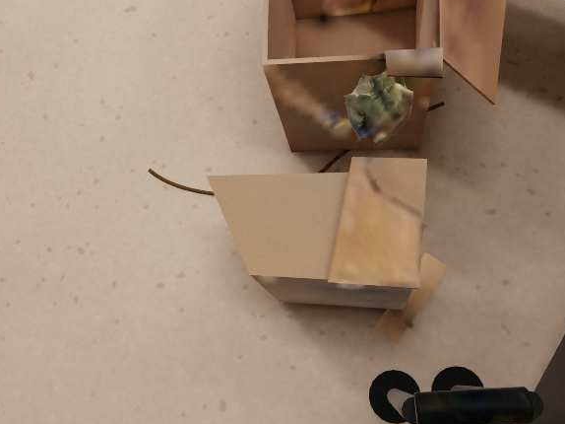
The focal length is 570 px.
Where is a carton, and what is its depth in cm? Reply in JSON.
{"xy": [352, 265], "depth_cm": 69.3}
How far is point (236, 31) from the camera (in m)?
1.105
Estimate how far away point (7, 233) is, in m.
1.058
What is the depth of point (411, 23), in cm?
105.4
